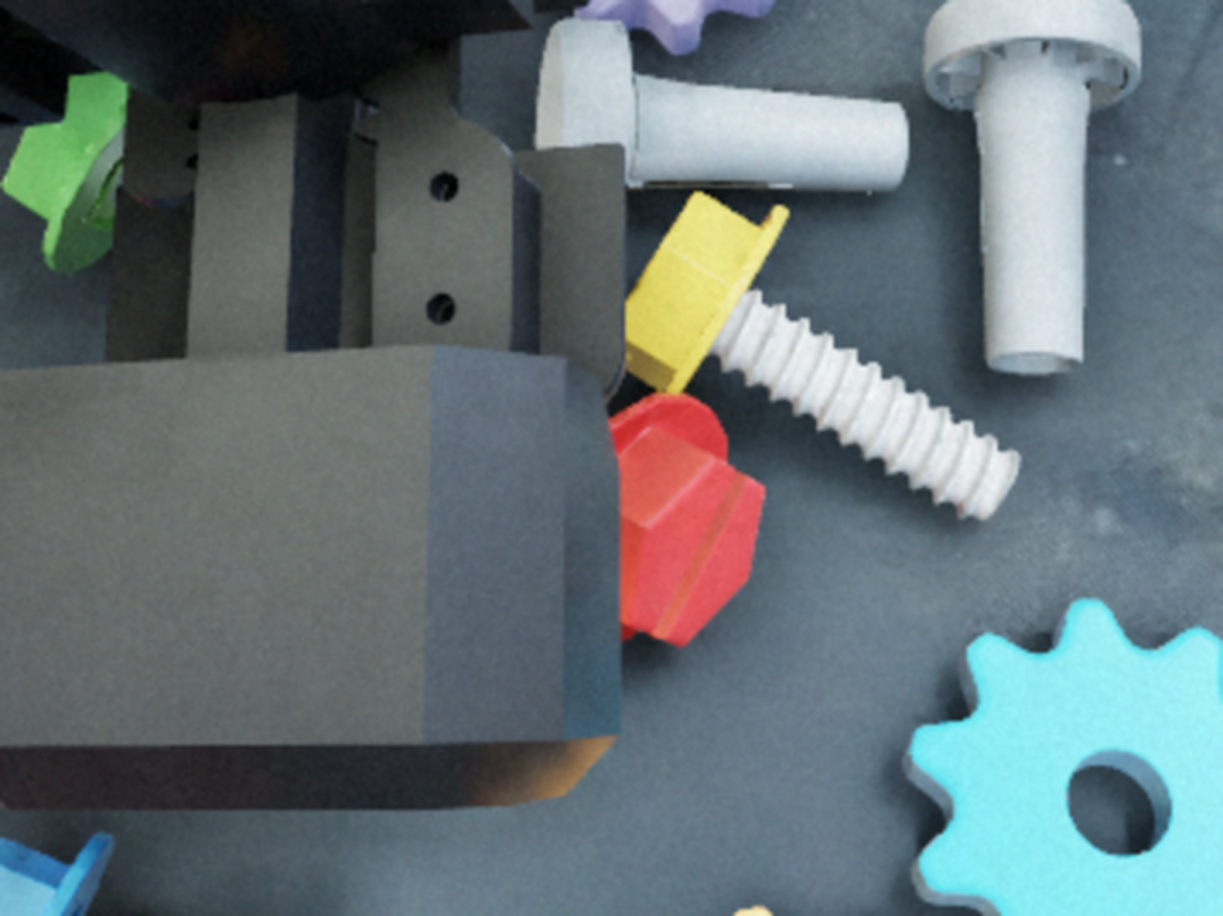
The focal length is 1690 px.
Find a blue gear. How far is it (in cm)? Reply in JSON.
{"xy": [1043, 705], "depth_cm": 22.4}
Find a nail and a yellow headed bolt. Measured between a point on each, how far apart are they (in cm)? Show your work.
Nail: at (695, 155), depth ≈ 25.4 cm
Yellow headed bolt: at (852, 401), depth ≈ 23.7 cm
Gap across the image ≈ 4.2 cm
Depth gap = 25.4 − 23.7 = 1.7 cm
Straight-line distance = √(gap across the image² + depth gap²) = √(4.2² + 1.7²) = 4.5 cm
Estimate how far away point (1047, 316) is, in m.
0.245
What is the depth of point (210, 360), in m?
0.150
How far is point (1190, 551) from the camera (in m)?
0.244
